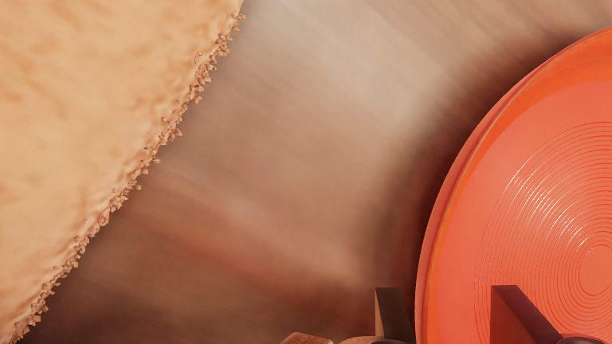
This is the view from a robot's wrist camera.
Which is farther away in this picture, the surface at (491, 107) or the surface at (214, 305)? Answer in JSON. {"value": "surface at (491, 107)"}
Let me check the distance from the surface at (431, 0) to the surface at (118, 215). In millimeters, please. Answer in JSON. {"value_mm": 115}
What depth does the camera see the surface at (431, 0) at? In millimeters, please. Answer in JSON. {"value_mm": 178}
What's the z-distance of the surface at (118, 215) from the camera? In millimeters, please. Answer in JSON. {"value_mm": 149}
Distance of the surface at (214, 305) relative to the surface at (577, 79)? In millimeters, please. Answer in JSON. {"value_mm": 150}
